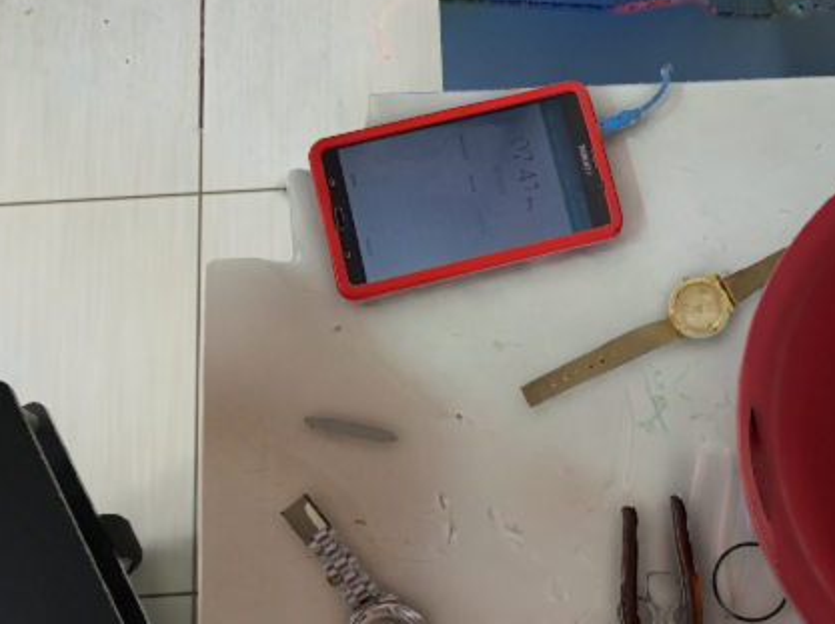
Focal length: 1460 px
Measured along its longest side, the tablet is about 18.5 cm.
